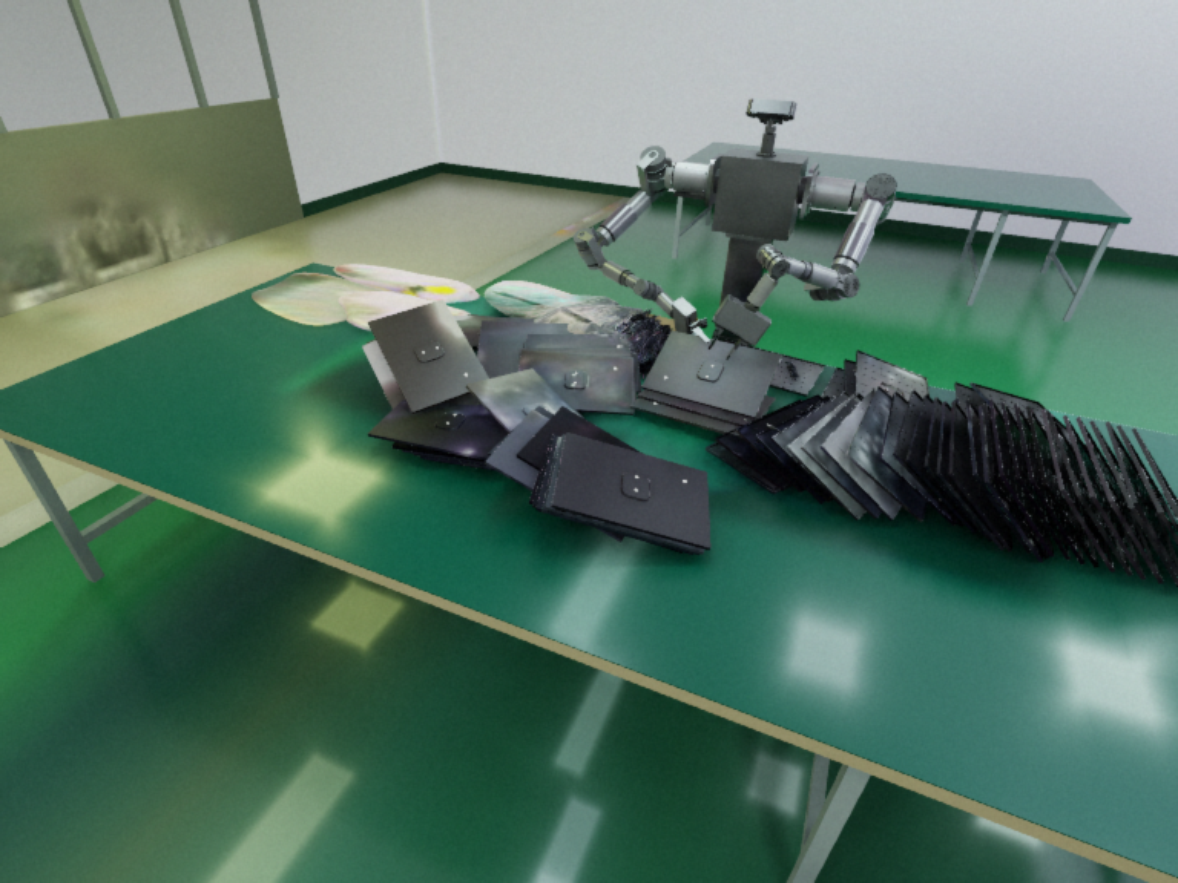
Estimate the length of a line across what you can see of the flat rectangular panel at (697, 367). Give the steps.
Physical size ≈ 37.1 cm
Opposite edges: (657, 357), (768, 386)
Size in pixels = sqrt((768 - 657)^2 + (386 - 357)^2) = 115 px
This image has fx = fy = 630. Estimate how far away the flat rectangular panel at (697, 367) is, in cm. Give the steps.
Distance from the camera = focal length * physical size / size in pixels = 630 * 37.1 / 115 = 203.2 cm
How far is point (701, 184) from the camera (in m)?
2.276
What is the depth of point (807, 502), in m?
1.639
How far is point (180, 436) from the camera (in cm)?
180.6
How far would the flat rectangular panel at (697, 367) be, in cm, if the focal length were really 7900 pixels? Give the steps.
Distance from the camera = focal length * physical size / size in pixels = 7900 * 37.1 / 115 = 2548.6 cm
